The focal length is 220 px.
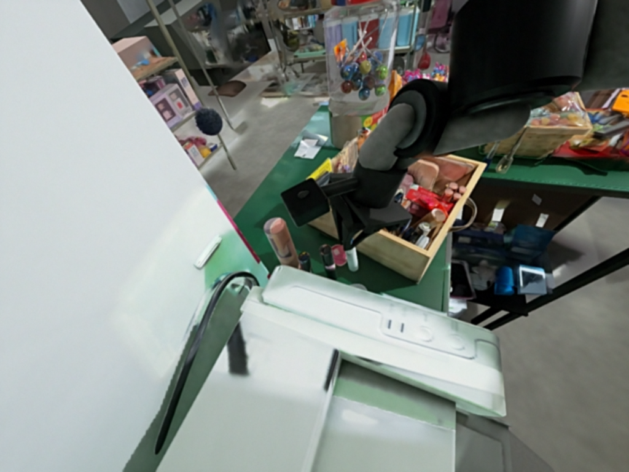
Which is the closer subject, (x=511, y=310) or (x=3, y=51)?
(x=3, y=51)

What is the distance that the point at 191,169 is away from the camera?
0.20 metres

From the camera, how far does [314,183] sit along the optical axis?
0.771ft

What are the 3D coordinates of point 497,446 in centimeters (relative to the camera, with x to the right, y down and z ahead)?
(21.3, 24.4, 25.4)

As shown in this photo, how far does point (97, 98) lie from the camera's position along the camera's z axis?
13.5 centimetres

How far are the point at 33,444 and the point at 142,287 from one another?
10.7 cm

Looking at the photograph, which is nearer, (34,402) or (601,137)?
(34,402)

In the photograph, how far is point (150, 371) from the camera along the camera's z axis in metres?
0.21

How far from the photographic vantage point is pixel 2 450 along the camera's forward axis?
0.13m

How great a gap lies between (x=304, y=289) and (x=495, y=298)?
1100 millimetres

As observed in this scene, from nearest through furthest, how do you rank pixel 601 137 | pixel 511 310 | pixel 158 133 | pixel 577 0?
pixel 577 0 < pixel 158 133 < pixel 601 137 < pixel 511 310

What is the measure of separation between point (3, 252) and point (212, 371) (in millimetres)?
152

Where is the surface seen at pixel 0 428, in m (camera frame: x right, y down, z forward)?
(-0.181, 0.111, 0.126)

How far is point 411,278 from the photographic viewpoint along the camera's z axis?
1.270ft

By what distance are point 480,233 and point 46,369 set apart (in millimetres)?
1145

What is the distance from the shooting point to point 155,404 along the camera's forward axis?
0.727ft

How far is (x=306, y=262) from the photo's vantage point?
0.34 m

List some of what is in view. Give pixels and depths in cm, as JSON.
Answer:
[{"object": "wooden tray", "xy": [411, 265], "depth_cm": 35.9}, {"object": "clear lollipop jar", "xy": [362, 37], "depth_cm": 44.9}]
